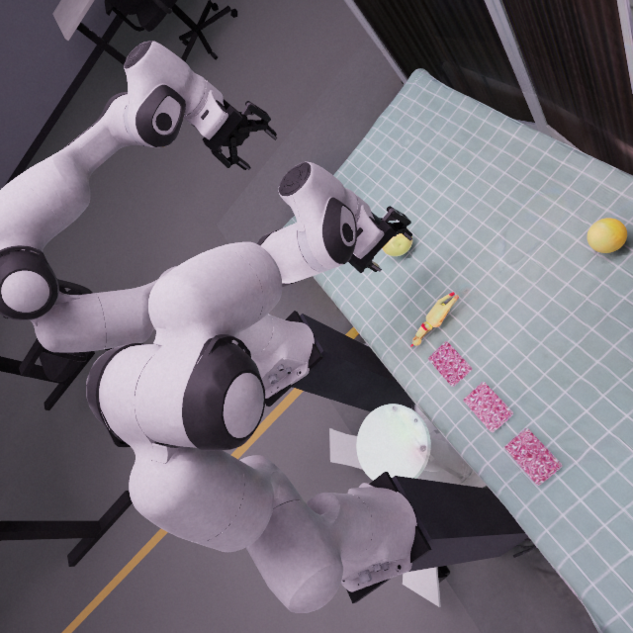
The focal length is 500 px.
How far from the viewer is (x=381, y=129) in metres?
1.372

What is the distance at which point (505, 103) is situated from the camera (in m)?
1.566

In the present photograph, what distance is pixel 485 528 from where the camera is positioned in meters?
1.207

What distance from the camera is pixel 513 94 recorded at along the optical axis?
150.0 cm

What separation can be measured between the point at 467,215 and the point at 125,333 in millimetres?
774

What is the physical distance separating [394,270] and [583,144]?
710 mm

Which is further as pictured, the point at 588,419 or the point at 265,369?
the point at 265,369

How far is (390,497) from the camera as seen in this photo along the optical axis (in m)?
0.977

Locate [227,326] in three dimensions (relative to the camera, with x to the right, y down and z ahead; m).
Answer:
(-0.101, 0.012, 0.564)

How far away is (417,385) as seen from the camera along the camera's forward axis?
1.068 metres

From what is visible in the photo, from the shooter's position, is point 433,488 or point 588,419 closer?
point 588,419

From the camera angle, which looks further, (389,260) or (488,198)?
(389,260)

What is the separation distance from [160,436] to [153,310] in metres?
0.138

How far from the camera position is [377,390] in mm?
1525

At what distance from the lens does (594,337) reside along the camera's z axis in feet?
2.904

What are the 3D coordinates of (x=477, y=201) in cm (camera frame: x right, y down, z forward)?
(36.3, -26.0, 111.7)

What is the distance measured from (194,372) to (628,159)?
120.0cm
